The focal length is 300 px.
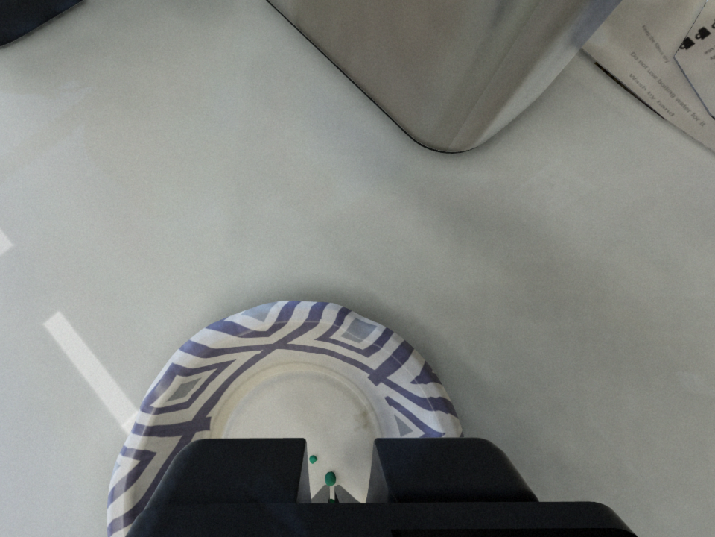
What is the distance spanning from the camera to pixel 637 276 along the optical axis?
20.0cm

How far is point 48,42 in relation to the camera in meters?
0.197

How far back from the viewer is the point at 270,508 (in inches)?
1.37

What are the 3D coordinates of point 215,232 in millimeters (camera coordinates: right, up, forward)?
(-90, 23, 178)

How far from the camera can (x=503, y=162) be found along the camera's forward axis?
210mm

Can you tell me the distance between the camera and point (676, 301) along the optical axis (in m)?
0.199

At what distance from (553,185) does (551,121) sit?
0.159 feet

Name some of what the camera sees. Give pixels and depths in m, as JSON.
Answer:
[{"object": "white printed paper", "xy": [654, 37], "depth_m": 0.244}]

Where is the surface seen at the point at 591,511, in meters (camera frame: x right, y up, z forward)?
(0.027, -0.028, 0.039)

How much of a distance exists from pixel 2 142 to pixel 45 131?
29 millimetres

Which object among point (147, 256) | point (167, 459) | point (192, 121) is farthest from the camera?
point (192, 121)

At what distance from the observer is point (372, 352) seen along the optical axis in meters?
0.142

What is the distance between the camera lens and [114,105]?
0.626 feet

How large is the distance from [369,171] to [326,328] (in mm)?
111

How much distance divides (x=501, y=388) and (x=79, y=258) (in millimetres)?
260

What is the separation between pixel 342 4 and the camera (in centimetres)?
17.1

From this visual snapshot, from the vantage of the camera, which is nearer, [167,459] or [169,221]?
[167,459]

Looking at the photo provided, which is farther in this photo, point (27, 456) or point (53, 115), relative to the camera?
point (53, 115)
